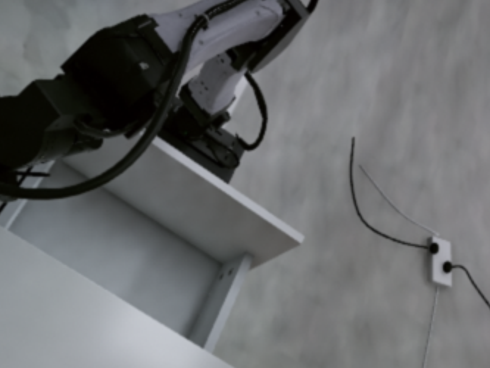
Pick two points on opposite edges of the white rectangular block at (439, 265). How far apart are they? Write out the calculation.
True span ≈ 15.9 cm
Edges: (439, 238), (439, 285)
Span in the image = 285 − 238 = 47 px
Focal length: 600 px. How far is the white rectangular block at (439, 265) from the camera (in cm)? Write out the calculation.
Depth = focal length × true span / span in the image = 600 × 15.9 / 47 = 203.0 cm
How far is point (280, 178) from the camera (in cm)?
183.1
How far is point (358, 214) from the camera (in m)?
1.908
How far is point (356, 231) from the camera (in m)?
1.888
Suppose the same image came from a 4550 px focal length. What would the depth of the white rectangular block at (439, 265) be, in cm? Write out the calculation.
Depth = focal length × true span / span in the image = 4550 × 15.9 / 47 = 1539.3 cm
